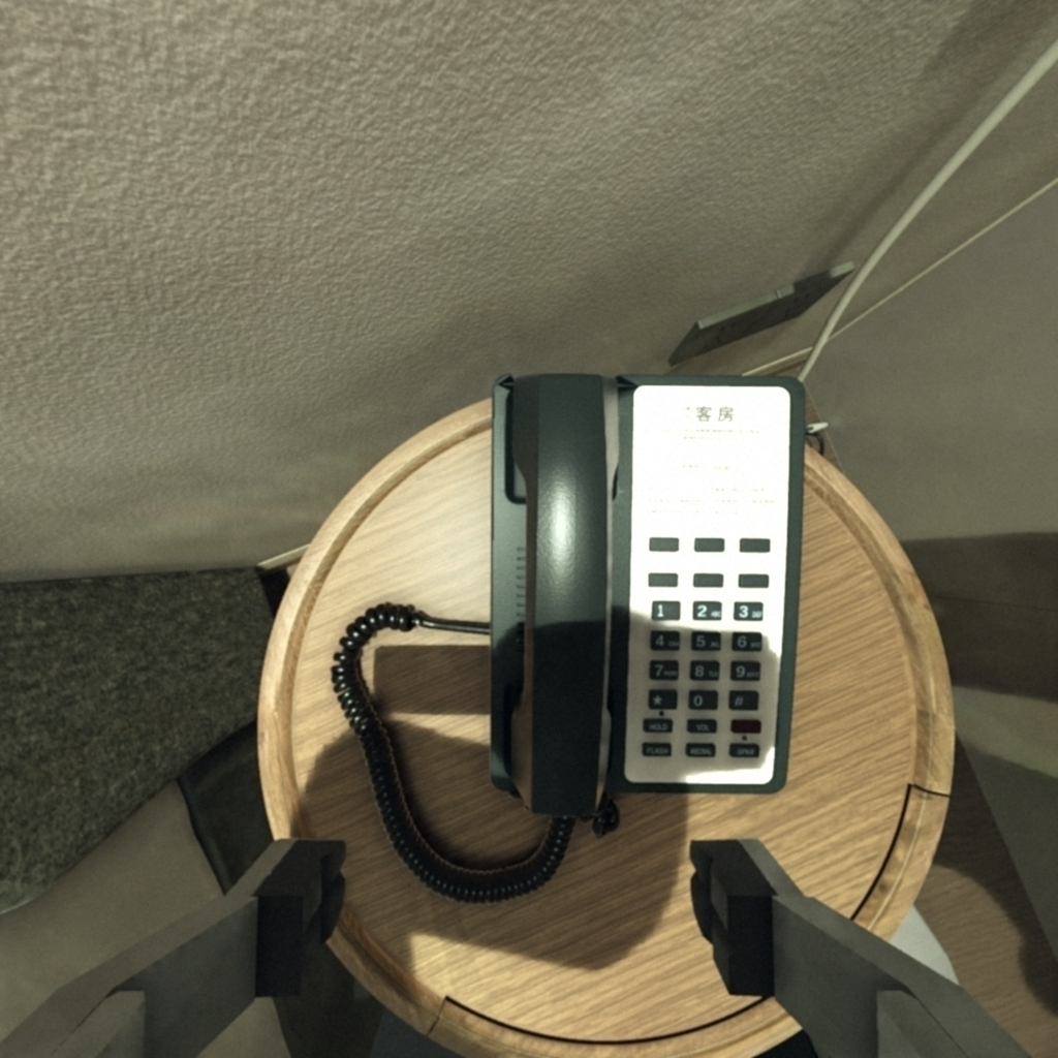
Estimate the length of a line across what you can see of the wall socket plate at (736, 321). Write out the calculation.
Actual span: about 17.9 cm
Endpoints: (677, 345), (839, 282)
Span in the image = sqrt((839 - 677)^2 + (345 - 282)^2) = 174 px
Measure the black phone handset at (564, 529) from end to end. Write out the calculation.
Actual span: about 18.7 cm
Endpoints: (564, 817), (565, 371)
Span in the image = sqrt((565 - 564)^2 + (817 - 371)^2) = 446 px
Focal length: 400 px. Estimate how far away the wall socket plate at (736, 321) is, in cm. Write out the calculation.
Depth = focal length * actual span / span in the image = 400 * 17.9 / 174 = 41.1 cm
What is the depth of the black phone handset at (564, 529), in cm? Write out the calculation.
Depth = focal length * actual span / span in the image = 400 * 18.7 / 446 = 16.8 cm
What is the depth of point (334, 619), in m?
0.234
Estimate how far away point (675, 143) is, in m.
0.186
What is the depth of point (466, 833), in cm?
23.0
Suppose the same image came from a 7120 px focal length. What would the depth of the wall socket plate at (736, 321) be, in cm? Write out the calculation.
Depth = focal length * actual span / span in the image = 7120 * 17.9 / 174 = 732.5 cm
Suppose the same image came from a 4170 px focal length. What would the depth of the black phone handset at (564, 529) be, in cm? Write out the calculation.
Depth = focal length * actual span / span in the image = 4170 * 18.7 / 446 = 174.8 cm
